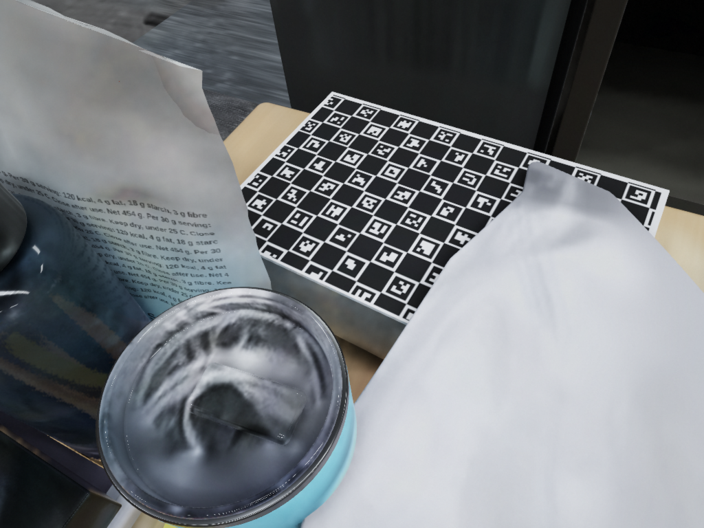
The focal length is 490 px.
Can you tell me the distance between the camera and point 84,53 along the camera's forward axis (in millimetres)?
179

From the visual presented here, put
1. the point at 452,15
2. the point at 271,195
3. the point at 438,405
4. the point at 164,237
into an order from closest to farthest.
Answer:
the point at 438,405
the point at 164,237
the point at 271,195
the point at 452,15

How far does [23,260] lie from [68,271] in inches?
0.72

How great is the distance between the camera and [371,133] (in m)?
0.367

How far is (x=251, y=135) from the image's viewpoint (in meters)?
0.535

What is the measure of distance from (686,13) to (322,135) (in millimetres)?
927

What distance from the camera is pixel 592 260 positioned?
0.897 feet

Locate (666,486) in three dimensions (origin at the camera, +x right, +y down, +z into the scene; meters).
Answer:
(0.136, 0.096, 0.210)

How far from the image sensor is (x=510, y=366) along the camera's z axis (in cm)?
23.2

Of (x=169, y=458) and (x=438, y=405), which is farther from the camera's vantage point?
(x=438, y=405)

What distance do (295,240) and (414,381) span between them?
0.129 m

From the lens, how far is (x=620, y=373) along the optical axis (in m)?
0.236

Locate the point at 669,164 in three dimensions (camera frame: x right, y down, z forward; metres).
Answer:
(0.507, -0.159, 0.777)

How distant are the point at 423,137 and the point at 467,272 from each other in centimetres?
13.7

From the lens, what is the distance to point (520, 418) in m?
0.218

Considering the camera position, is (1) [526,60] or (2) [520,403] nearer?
(2) [520,403]

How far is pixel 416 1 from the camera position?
25.03 inches

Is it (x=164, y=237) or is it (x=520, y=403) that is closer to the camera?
(x=520, y=403)

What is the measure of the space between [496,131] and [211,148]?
65.9 cm

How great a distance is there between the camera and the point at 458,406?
0.218 meters

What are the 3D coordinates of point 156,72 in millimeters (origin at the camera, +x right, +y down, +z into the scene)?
(-70, -69, 175)

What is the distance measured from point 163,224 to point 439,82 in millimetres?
588

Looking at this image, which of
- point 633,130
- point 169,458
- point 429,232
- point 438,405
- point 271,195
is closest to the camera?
point 169,458
